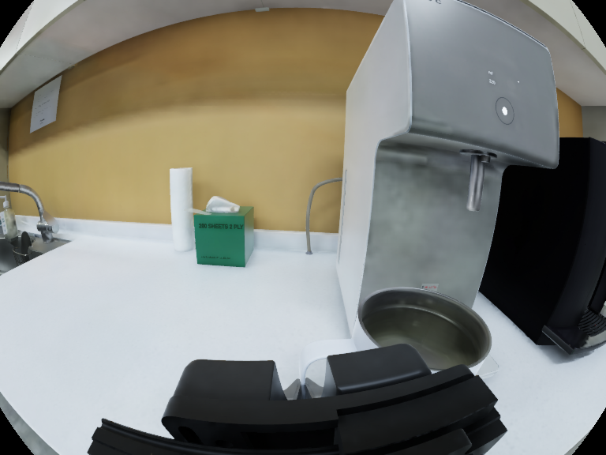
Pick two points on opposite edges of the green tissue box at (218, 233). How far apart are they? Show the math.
Real span ≈ 15.5 cm
Edges: (218, 195), (218, 265)
Span in the image = 265 - 195 = 70 px
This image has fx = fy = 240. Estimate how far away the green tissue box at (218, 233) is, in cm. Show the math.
Depth = focal length × real span / span in the image = 240 × 15.5 / 70 = 53.1 cm
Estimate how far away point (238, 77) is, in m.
0.546
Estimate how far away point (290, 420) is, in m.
0.029
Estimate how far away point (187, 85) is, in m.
0.550
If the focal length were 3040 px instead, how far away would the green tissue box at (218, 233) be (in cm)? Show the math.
Depth = focal length × real span / span in the image = 3040 × 15.5 / 70 = 673.1 cm
